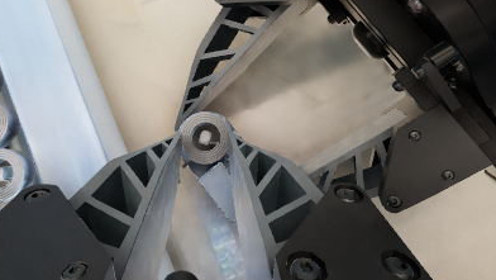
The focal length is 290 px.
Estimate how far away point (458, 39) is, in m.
0.073
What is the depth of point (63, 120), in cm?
11.1
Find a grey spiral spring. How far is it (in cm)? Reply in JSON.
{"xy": [196, 142], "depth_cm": 12.7}
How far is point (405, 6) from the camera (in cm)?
8.4
